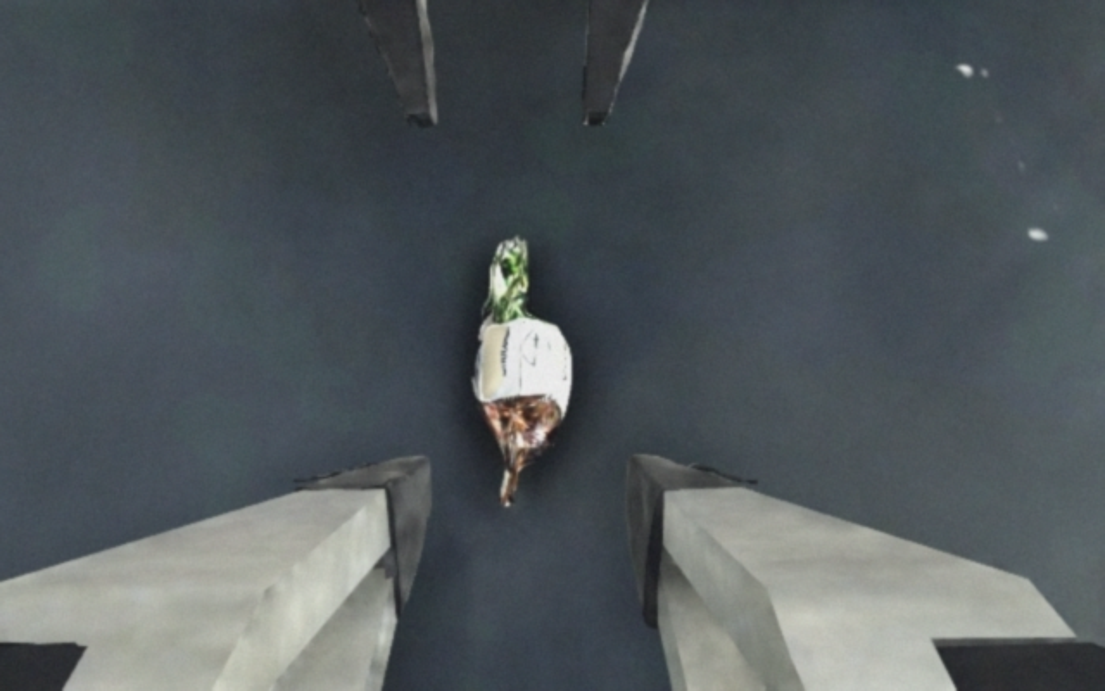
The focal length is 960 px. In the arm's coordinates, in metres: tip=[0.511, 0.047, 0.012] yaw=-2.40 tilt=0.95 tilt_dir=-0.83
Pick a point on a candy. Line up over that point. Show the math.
Candy: pixel (536, 399)
Spot straight below the gripper: (532, 609)
Offset right in the picture ≈ 0.001 m
Offset up in the picture ≈ 0.040 m
Picture right, in the arm's axes = (cos(yaw), sin(yaw)) = (cos(-2.40), sin(-2.40)) = (-0.737, -0.675)
Picture up, in the arm's axes = (-sin(yaw), cos(yaw)) = (0.675, -0.737)
Move = offset right × picture right + offset up × picture up = 0.001 × (-0.737, -0.675) + 0.040 × (0.675, -0.737) = (0.026, -0.030) m
New position = tip + move = (0.511, 0.047) + (0.026, -0.030) = (0.537, 0.017) m
Length of the move = √(0.026² + (-0.030)²) = 0.040 m
Lined up before moving (within 0.02 m)? 0.040 ≥ 0.02, so no
